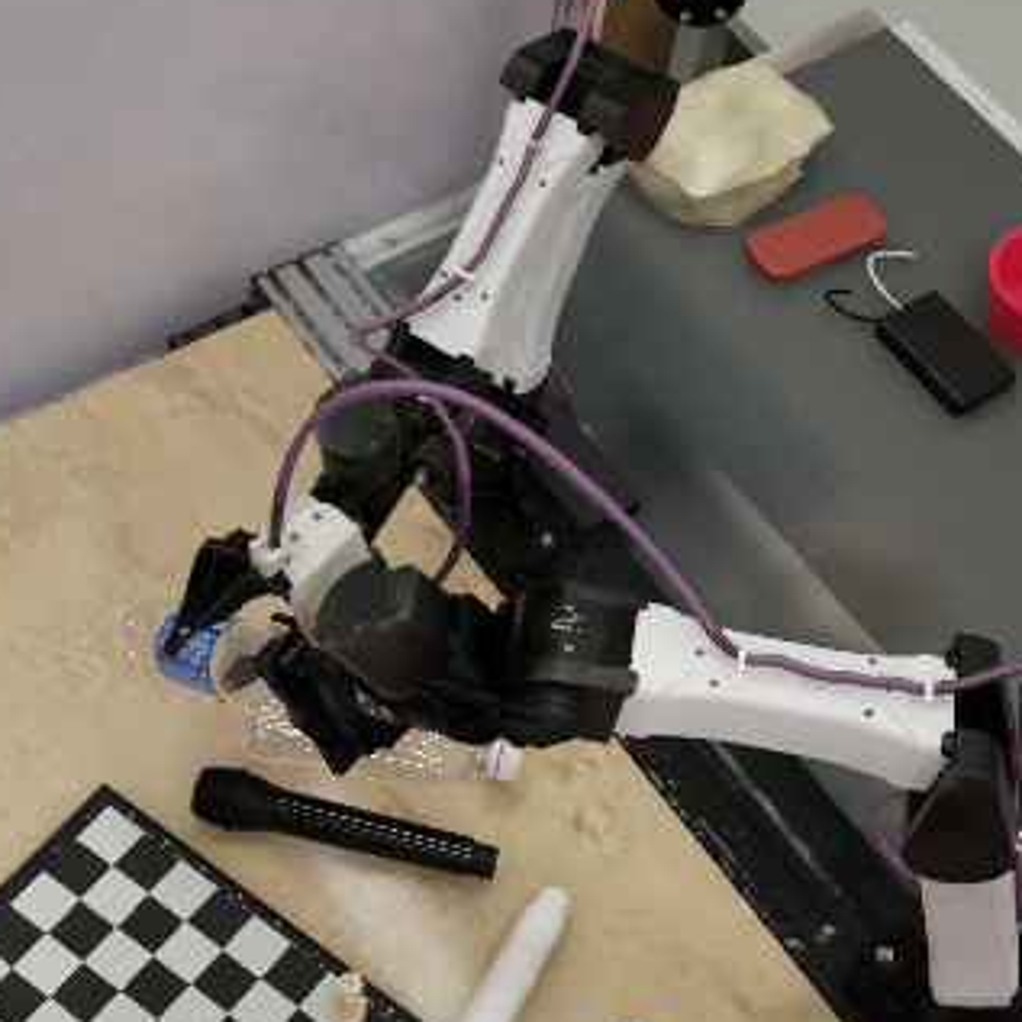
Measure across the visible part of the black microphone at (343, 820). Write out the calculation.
Physical span: about 23.3 cm
Edges: (194, 791), (499, 851)
Span in the image = sqrt((499 - 194)^2 + (851 - 791)^2) = 311 px
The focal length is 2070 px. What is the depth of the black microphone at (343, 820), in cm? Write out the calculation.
Depth = focal length * physical span / span in the image = 2070 * 23.3 / 311 = 155.1 cm
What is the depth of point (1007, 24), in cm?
216.7
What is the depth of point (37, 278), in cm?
170.3
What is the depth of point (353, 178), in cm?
184.4
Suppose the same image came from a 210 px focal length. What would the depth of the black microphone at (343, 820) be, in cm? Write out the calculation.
Depth = focal length * physical span / span in the image = 210 * 23.3 / 311 = 15.7 cm
